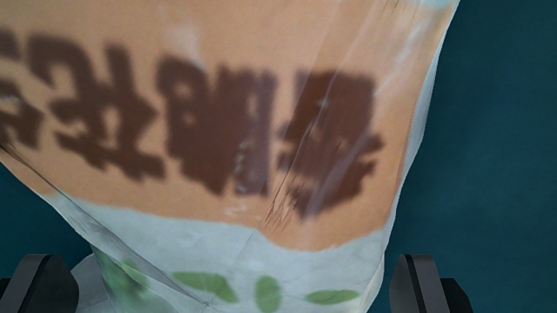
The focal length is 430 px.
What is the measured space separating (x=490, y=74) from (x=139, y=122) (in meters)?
0.07

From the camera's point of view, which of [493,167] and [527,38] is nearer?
[527,38]

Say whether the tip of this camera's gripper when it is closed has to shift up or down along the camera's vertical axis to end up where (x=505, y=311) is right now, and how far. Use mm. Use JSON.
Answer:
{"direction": "down", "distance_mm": 35}

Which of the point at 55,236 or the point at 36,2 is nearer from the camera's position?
the point at 36,2

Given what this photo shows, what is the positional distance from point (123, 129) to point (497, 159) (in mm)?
92

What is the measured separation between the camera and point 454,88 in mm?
96

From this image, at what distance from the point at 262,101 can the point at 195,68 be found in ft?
0.04

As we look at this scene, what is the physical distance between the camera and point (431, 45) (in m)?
0.06

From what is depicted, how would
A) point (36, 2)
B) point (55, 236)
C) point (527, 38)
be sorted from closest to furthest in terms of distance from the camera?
1. point (36, 2)
2. point (527, 38)
3. point (55, 236)

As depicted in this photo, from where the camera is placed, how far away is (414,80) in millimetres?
63

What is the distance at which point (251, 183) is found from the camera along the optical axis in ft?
0.23

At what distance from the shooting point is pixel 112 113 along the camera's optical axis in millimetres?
64

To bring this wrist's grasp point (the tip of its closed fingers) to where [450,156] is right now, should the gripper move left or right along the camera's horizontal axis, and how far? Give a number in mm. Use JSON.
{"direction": "right", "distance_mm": 56}

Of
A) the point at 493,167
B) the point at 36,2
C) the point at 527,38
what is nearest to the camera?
the point at 36,2

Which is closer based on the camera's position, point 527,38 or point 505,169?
point 527,38

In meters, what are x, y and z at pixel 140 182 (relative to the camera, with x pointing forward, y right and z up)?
(0.071, -0.023, -0.004)

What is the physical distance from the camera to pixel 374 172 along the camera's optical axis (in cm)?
7.2

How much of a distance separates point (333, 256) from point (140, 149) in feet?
0.13

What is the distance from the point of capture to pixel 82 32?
2.28 inches

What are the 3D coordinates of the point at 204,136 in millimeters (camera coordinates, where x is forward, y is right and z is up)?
(66, -11, 3)

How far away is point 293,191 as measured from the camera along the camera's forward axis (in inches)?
2.84

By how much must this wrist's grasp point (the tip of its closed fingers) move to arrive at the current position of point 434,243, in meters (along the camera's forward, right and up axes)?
(0.020, 0.062, -0.002)

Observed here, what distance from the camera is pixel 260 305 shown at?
94mm

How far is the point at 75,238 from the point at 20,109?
0.271ft

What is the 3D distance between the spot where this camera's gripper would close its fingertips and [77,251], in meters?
0.06

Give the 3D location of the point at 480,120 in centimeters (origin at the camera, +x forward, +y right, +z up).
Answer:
(10.2, 4.8, 0.9)
